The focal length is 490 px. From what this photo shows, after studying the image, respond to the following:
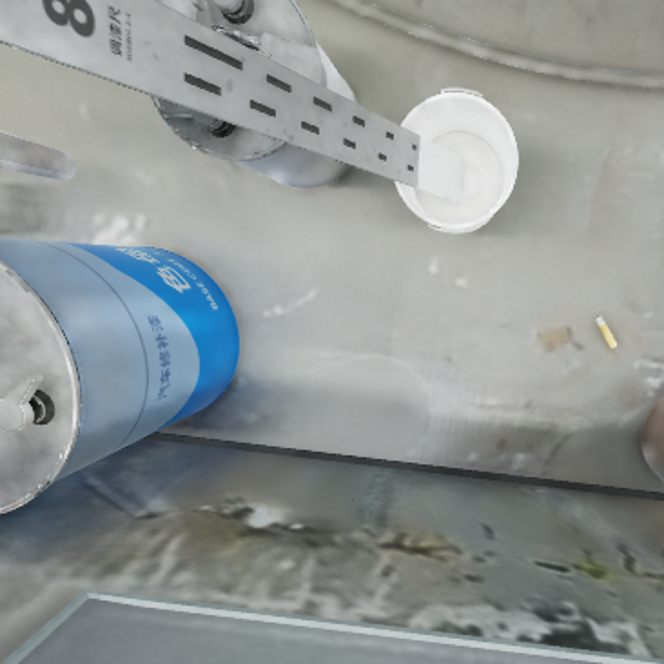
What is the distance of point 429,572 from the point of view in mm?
322

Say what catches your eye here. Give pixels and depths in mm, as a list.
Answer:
- white paint cup [488,173]: 393 mm
- grey mixing ruler [118,28]: 223 mm

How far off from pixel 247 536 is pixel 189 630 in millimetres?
217

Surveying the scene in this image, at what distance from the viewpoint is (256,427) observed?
1.777 feet

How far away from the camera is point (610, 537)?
1.164 ft

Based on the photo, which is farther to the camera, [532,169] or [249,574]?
[532,169]

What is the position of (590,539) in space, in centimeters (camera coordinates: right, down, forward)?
(21.7, 17.6, 35.3)

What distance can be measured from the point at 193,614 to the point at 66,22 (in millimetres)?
207

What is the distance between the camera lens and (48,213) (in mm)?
575

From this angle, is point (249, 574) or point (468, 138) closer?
point (249, 574)

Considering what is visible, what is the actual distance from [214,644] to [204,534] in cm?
23.3

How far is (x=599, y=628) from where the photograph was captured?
0.255 metres

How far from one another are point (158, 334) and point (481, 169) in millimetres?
281

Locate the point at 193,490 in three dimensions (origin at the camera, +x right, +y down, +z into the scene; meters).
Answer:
(-0.107, 0.141, 0.454)

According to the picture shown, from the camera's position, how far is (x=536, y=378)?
17.69 inches

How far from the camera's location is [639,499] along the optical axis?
0.422 meters

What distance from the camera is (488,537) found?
0.362m
